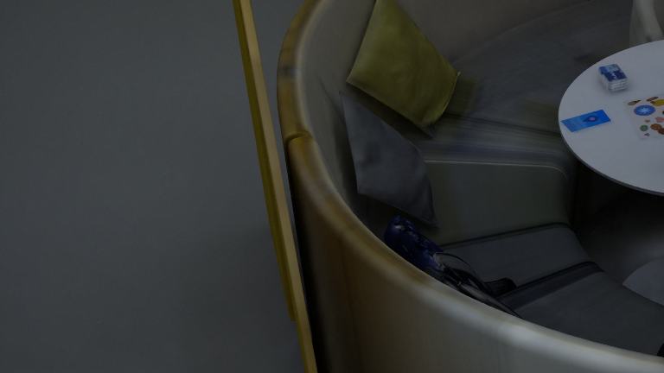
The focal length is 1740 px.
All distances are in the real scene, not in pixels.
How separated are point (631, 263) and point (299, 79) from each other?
4.214 feet

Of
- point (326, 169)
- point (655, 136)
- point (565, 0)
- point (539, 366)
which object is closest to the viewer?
point (539, 366)

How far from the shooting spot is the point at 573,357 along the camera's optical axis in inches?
142.06

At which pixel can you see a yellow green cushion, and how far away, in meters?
(403, 50), 5.169 meters

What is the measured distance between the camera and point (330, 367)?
15.123 ft

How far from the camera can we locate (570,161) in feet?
16.459

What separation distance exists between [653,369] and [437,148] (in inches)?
65.42

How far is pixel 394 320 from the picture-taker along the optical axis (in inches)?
156.55

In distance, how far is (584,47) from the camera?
5.464 meters

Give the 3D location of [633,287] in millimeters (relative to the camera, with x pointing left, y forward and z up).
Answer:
(-897, 5166, -300)

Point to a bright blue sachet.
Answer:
(596, 116)

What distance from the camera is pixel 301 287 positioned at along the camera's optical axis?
3.626 metres

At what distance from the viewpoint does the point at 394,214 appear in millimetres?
4847

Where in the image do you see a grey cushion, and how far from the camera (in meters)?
(389, 175), 4.667 meters

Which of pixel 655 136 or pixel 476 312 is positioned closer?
pixel 476 312

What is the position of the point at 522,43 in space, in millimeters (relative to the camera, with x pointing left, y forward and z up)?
(-607, 5528, 456)

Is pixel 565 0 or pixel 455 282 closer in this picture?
pixel 455 282

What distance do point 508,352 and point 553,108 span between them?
5.347 feet

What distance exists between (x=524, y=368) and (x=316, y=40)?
153.1 centimetres

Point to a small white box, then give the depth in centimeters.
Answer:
(614,72), 484.2 centimeters

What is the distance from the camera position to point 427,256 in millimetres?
4376
